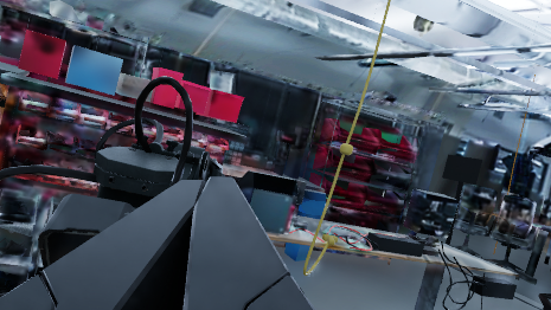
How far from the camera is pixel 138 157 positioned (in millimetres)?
363

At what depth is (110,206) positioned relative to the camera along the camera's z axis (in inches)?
11.72

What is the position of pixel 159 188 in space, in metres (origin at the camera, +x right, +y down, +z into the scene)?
(-0.079, 0.023, 0.344)

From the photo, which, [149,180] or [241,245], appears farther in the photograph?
[149,180]

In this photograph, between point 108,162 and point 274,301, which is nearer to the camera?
point 274,301

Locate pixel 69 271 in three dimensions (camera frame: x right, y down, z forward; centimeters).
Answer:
(-2.1, 1.2, 5.1)

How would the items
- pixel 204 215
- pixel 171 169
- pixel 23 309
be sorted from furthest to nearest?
pixel 171 169 > pixel 204 215 > pixel 23 309

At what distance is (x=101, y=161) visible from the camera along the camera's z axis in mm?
343

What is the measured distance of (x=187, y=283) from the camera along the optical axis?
0.162 feet

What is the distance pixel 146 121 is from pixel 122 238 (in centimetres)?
40.5

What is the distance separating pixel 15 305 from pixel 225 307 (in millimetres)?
19

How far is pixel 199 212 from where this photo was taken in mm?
66

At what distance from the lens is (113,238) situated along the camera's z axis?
59 mm

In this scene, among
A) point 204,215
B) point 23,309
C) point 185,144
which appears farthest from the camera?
point 185,144

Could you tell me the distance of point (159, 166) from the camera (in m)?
0.354

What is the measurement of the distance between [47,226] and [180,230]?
0.802ft

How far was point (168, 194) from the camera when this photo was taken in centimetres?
7.4

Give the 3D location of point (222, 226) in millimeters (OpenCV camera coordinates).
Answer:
(-7, 9, 62)

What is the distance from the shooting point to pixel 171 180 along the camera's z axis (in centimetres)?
34.8

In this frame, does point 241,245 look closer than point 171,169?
Yes

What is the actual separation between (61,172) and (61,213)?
0.058 meters

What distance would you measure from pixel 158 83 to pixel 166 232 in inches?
10.46
